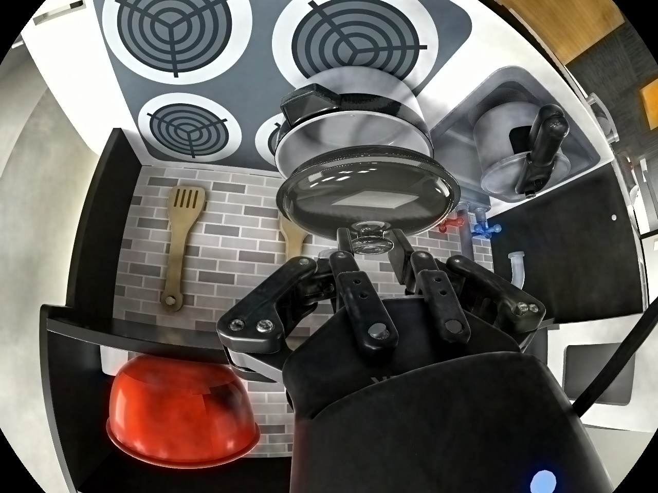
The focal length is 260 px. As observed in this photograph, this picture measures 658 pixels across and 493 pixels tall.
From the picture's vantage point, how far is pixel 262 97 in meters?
0.19

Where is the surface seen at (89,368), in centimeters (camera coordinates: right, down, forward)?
(-23.6, 12.1, 15.6)

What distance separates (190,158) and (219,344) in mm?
223

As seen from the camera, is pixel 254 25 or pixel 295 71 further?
pixel 295 71

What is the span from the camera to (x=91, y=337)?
11.9 centimetres

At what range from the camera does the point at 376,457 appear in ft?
0.10

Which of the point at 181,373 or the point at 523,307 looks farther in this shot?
the point at 181,373

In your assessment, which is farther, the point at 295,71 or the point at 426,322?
the point at 295,71

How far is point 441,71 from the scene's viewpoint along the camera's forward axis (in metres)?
0.15

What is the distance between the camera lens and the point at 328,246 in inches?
12.82

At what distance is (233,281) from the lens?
0.28 metres

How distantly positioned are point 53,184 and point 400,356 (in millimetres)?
584

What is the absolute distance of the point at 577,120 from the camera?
0.512 ft

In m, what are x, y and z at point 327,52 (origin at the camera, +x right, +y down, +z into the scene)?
(-0.001, -0.137, 0.147)

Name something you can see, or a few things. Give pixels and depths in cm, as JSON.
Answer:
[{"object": "dark grey lid", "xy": [394, 184], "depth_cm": 12.0}, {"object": "grey pot", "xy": [529, 154], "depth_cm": 20.5}, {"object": "wooden turner", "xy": [182, 212], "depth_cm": 26.9}, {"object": "red bowl", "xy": [195, 418], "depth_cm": 10.4}]

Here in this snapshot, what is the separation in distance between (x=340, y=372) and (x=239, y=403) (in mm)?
109

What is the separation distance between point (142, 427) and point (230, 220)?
0.797 ft

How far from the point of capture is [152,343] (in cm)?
13.5
